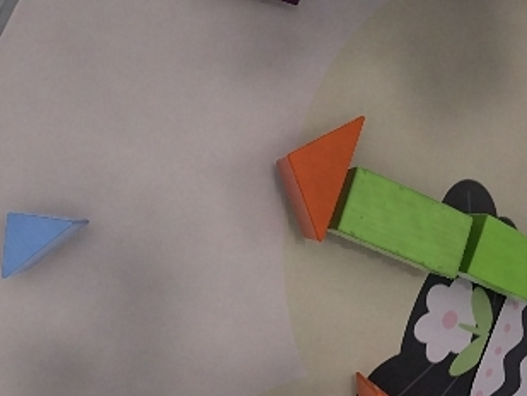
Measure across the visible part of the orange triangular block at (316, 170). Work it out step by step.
Physical size ≈ 2.7 cm
Opposite edges: (280, 159), (344, 180)
Apparent size = √((344 - 280)² + (180 - 159)²) = 67 px
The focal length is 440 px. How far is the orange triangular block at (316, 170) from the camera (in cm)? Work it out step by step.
Depth = focal length · physical size / apparent size = 440 · 2.7 / 67 = 17.7 cm
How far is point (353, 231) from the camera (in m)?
0.17
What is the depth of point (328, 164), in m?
0.17
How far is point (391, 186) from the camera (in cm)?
17.0
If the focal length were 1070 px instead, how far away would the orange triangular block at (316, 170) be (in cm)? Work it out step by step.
Depth = focal length · physical size / apparent size = 1070 · 2.7 / 67 = 43.1 cm
